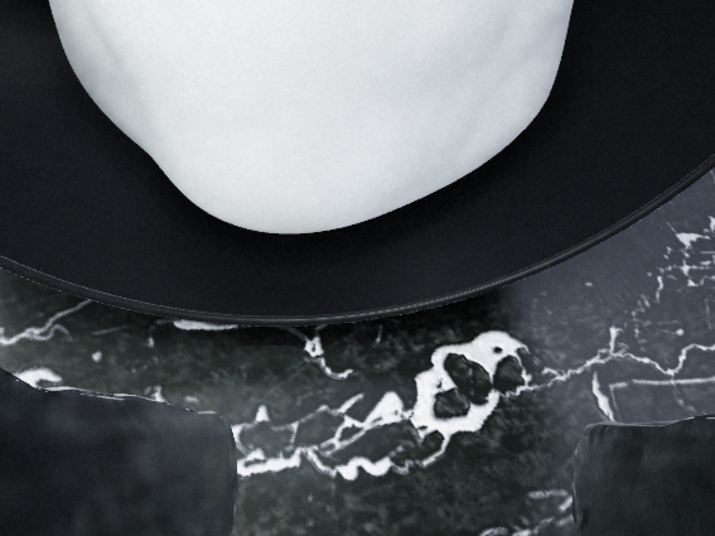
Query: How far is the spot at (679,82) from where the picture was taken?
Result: 22.9 centimeters
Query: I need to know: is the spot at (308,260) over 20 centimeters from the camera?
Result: yes
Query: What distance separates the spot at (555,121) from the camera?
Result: 25.4 centimeters
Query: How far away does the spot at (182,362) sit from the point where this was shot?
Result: 23.7 centimeters
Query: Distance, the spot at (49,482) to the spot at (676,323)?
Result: 24.5 centimeters
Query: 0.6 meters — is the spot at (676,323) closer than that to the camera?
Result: yes
